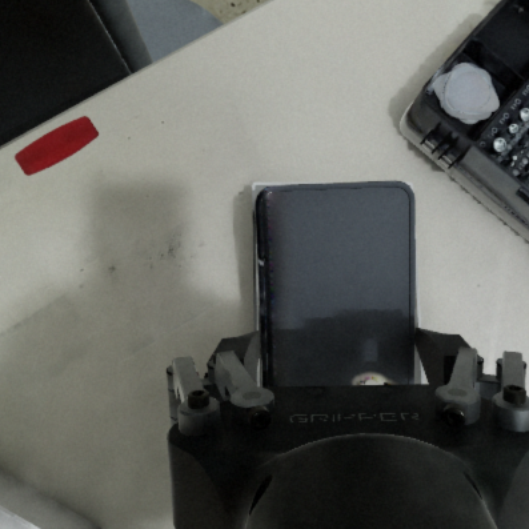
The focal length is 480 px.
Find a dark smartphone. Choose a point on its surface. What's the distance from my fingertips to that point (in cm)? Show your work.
Where the fingertips would meet: at (336, 330), depth ≈ 23.4 cm
Dark smartphone: at (331, 296), depth ≈ 22.2 cm
Forward = object depth - fingertip depth = 22.2 - 23.4 = -1.2 cm
Right of the fingertips ≈ -0.3 cm
Down from the fingertips ≈ -1.7 cm
Total distance = sqrt(forward^2 + right^2 + down^2) = sqrt((-1.2)^2 + (-0.3)^2 + (-1.7)^2) = 2.1 cm
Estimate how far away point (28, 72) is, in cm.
36.8
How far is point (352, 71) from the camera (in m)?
0.292
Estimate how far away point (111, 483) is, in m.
0.250
